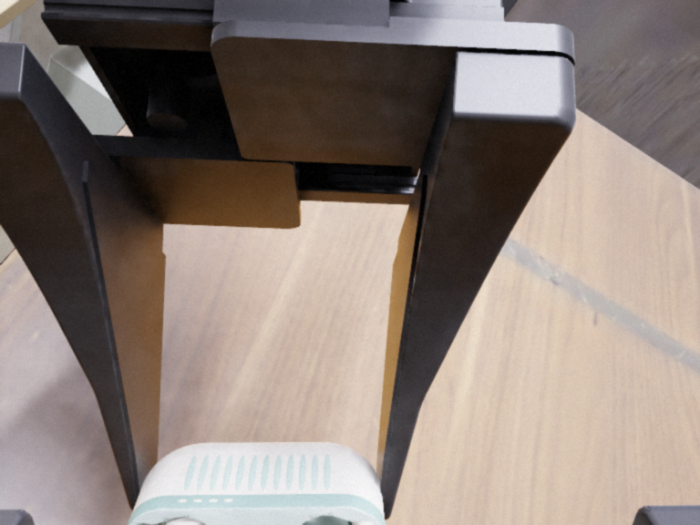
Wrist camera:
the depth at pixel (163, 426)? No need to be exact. 29 centimeters, roughly.
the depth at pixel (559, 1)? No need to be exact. 174 centimeters, roughly.
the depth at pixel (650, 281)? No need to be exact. 52 centimeters, roughly.
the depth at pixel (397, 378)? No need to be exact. 16 centimeters, roughly.
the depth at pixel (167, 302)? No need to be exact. 32 centimeters, roughly.
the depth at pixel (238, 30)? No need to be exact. 12 centimeters, roughly.
